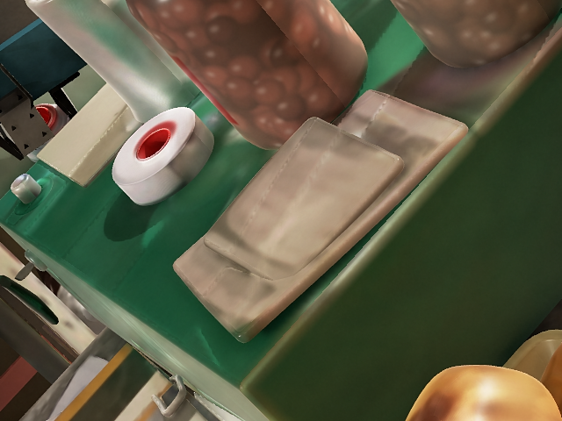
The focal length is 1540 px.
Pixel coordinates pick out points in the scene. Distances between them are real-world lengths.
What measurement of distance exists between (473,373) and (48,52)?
49.8 cm

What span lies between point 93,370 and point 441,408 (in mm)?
392

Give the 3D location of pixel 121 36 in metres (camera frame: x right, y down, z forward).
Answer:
(-0.097, -0.106, 0.935)

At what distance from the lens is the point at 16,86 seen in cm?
110.4

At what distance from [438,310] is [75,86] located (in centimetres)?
56.6

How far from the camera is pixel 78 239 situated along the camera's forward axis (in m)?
0.931

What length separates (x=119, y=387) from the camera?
97.6 centimetres

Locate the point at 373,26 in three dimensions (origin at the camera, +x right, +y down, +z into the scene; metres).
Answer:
(0.054, -0.107, 0.892)

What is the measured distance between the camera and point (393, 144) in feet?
2.590

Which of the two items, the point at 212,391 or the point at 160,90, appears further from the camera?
the point at 160,90

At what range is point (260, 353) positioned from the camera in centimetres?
74.0

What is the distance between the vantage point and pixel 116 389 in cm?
97.7

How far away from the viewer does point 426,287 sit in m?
0.770

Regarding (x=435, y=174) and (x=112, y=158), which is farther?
(x=112, y=158)

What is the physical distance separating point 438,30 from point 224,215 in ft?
0.497

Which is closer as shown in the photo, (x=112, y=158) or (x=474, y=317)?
(x=474, y=317)

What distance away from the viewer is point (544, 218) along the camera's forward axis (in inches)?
31.39

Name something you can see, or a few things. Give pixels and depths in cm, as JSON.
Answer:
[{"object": "curved grey-beige bracket", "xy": [176, 400], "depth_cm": 91.6}]
